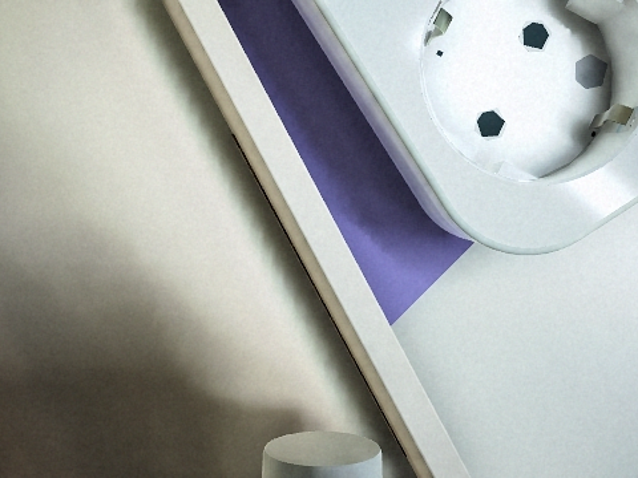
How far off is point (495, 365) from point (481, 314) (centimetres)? Approximately 1.2 centimetres
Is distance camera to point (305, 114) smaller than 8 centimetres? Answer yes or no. No
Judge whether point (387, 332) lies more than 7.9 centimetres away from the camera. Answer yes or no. Yes
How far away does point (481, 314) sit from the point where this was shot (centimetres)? Approximately 18.3 centimetres
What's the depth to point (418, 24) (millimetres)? Approximately 139 millimetres
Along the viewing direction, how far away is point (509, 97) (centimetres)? Approximately 15.7 centimetres
